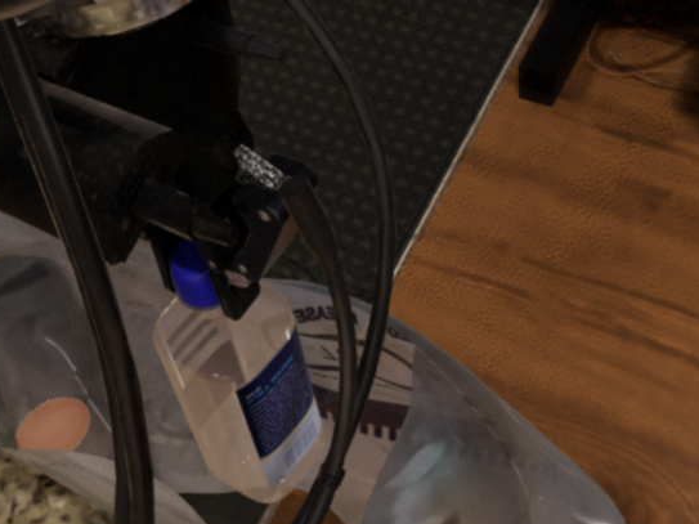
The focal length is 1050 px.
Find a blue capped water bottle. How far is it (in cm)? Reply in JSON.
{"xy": [259, 398], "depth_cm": 52.6}
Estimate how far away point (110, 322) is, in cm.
21.4
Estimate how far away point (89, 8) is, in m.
0.337
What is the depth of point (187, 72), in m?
0.373
